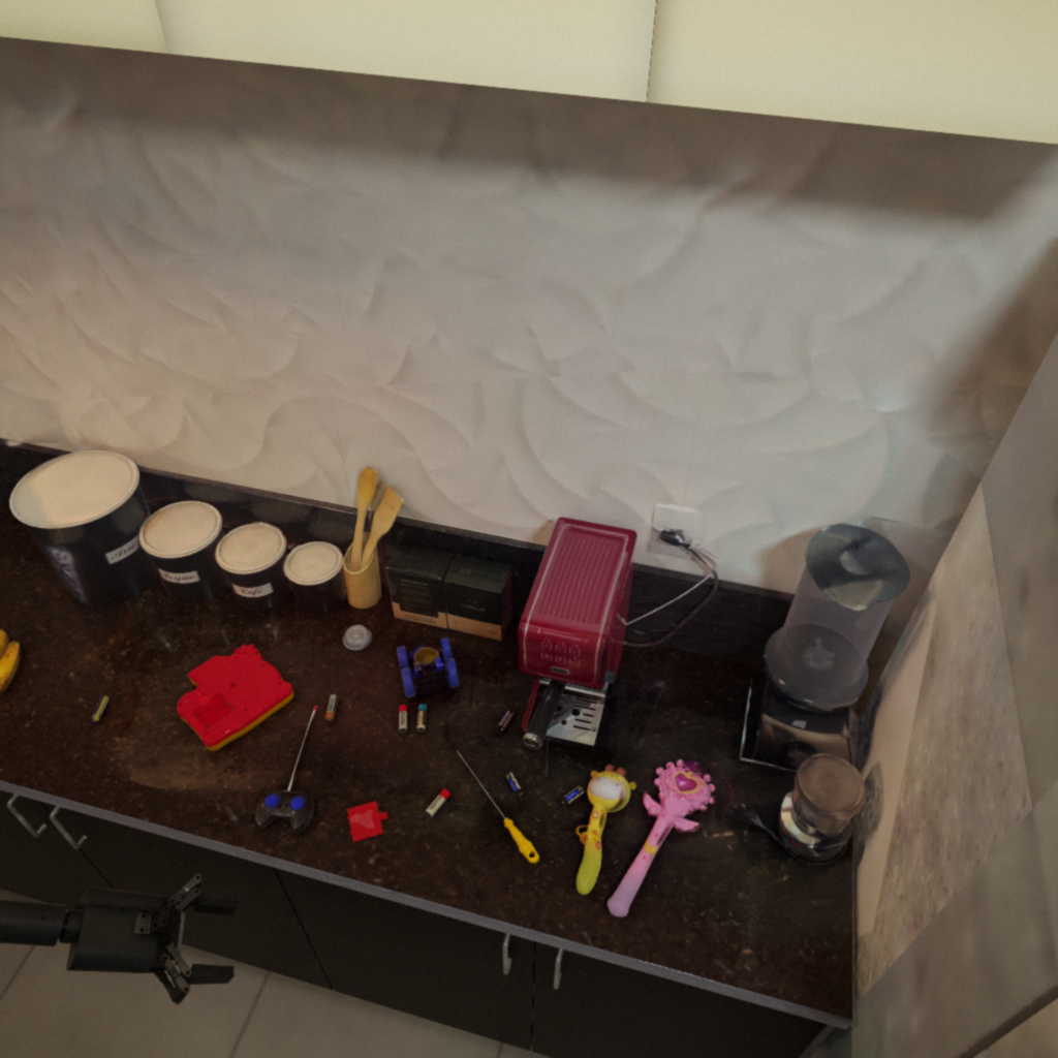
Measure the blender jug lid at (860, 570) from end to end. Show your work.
Physical span ≈ 14.8 cm
Endpoints: (820, 530), (890, 600)
Apparent span = √((890 - 820)² + (600 - 530)²) = 99 px
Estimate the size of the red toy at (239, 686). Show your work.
Physical span ≈ 16.9 cm
Endpoints: (188, 723), (271, 664)
Apparent span = √((271 - 188)² + (723 - 664)²) = 102 px
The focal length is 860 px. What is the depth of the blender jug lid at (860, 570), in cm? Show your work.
Depth = focal length · physical span / apparent span = 860 · 14.8 / 99 = 128.6 cm
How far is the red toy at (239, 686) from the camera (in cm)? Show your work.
Depth = focal length · physical span / apparent span = 860 · 16.9 / 102 = 142.5 cm
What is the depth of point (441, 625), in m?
1.648
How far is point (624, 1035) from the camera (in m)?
1.563
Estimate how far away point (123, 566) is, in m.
1.636
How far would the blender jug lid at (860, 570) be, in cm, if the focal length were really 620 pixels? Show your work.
Depth = focal length · physical span / apparent span = 620 · 14.8 / 99 = 92.7 cm
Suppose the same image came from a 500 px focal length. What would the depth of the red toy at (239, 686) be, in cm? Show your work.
Depth = focal length · physical span / apparent span = 500 · 16.9 / 102 = 82.8 cm
